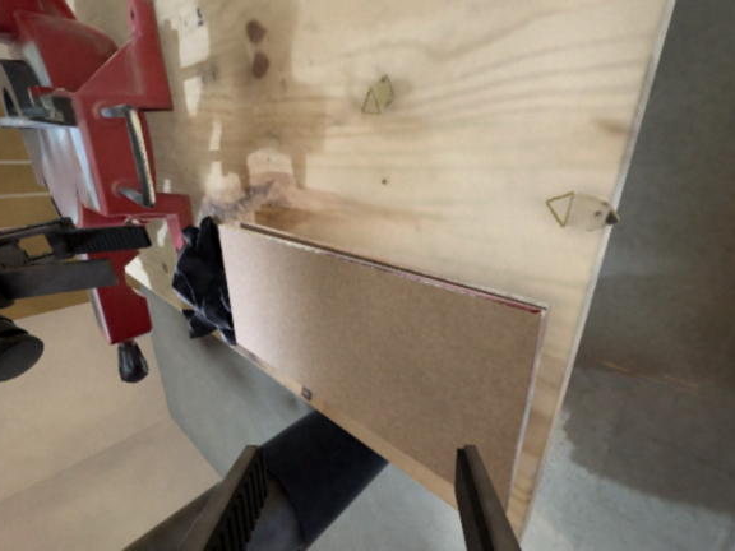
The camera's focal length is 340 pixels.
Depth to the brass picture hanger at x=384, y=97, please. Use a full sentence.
Seen from the camera, the brass picture hanger at x=384, y=97 lies at a depth of 20.8 cm.

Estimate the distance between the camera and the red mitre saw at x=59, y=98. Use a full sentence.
The depth of the red mitre saw at x=59, y=98 is 35.2 cm.

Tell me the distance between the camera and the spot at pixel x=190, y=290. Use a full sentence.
Looking through the camera, the spot at pixel x=190, y=290 is about 41.7 cm away.

